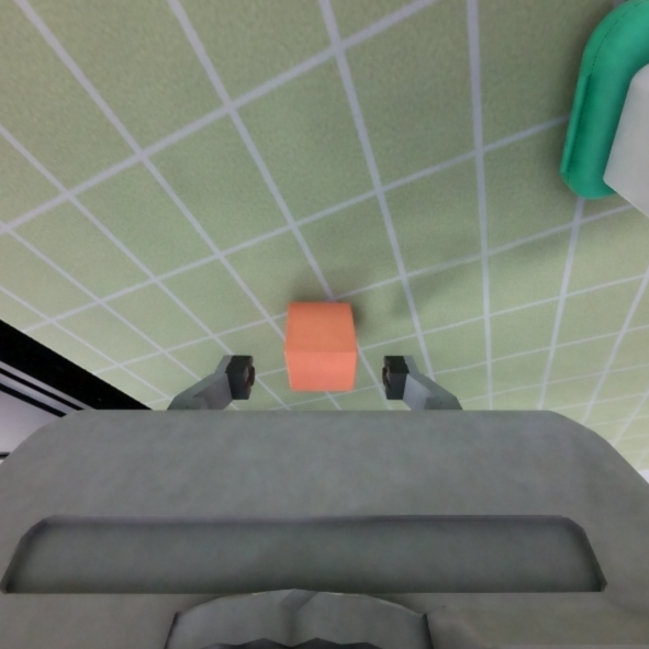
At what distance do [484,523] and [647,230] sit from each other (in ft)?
0.492

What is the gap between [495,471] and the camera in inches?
3.53

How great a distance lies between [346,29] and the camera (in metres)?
0.083

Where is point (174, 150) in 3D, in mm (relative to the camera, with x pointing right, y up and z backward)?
(-56, 65, -107)

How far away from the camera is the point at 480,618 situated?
0.060 m

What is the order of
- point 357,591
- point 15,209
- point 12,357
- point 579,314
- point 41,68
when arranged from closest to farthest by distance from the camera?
point 357,591 < point 41,68 < point 15,209 < point 579,314 < point 12,357

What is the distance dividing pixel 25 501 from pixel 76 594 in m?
0.035

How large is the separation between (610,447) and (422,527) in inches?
2.72

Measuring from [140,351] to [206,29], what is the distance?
17.4cm

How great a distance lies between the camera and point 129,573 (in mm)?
73

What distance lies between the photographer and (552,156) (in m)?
0.107

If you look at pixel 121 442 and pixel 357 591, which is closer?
pixel 357 591

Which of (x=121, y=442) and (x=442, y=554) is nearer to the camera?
(x=442, y=554)

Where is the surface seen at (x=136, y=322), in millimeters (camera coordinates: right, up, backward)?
(-110, 2, -174)

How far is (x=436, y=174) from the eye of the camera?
4.43 inches

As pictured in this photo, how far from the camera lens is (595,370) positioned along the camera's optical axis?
207 millimetres

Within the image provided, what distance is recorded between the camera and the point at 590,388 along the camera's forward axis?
224 mm
